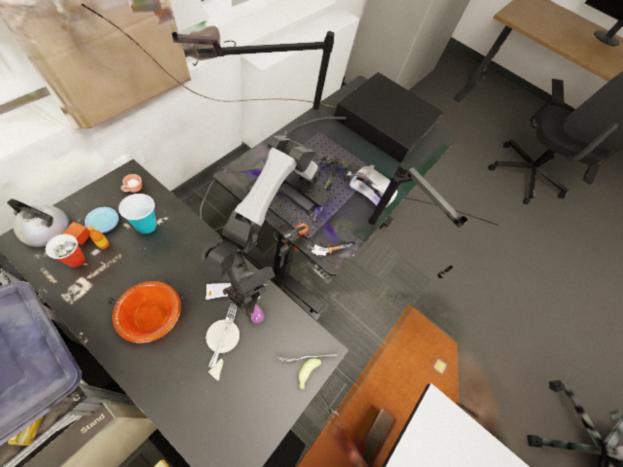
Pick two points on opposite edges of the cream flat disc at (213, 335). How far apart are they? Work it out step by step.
Actual size ≈ 8.0 cm
Edge pixels: (209, 346), (220, 320)
Apparent size = √((220 − 209)² + (346 − 320)²) = 28 px
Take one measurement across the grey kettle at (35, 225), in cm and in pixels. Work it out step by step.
Actual size ≈ 12.9 cm
Edge pixels: (32, 246), (40, 204)
Apparent size = √((40 − 32)² + (246 − 204)²) = 43 px
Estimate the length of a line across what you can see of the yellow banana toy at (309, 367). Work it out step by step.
Actual size ≈ 7.9 cm
Edge pixels: (299, 383), (315, 359)
Apparent size = √((315 − 299)² + (383 − 359)²) = 29 px
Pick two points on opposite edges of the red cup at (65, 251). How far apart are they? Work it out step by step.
Actual size ≈ 7.8 cm
Edge pixels: (61, 261), (72, 236)
Apparent size = √((72 − 61)² + (261 − 236)²) = 27 px
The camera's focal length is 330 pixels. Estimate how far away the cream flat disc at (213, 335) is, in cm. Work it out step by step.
Depth = focal length × actual size ÷ apparent size = 330 × 8.0 ÷ 28 = 94.3 cm
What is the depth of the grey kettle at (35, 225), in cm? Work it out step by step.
Depth = focal length × actual size ÷ apparent size = 330 × 12.9 ÷ 43 = 99.0 cm
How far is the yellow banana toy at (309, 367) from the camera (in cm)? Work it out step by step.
Depth = focal length × actual size ÷ apparent size = 330 × 7.9 ÷ 29 = 89.9 cm
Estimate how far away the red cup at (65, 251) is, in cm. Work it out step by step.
Depth = focal length × actual size ÷ apparent size = 330 × 7.8 ÷ 27 = 95.3 cm
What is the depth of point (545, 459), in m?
1.650
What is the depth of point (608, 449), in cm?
156.6
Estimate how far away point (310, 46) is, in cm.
125.2
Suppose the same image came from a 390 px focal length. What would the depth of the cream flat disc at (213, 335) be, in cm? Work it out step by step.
Depth = focal length × actual size ÷ apparent size = 390 × 8.0 ÷ 28 = 111.4 cm
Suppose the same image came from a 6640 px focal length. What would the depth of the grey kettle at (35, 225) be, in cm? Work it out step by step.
Depth = focal length × actual size ÷ apparent size = 6640 × 12.9 ÷ 43 = 1992.0 cm
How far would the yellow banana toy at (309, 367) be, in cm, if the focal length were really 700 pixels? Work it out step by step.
Depth = focal length × actual size ÷ apparent size = 700 × 7.9 ÷ 29 = 190.7 cm
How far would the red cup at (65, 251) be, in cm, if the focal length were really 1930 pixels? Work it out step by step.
Depth = focal length × actual size ÷ apparent size = 1930 × 7.8 ÷ 27 = 557.6 cm
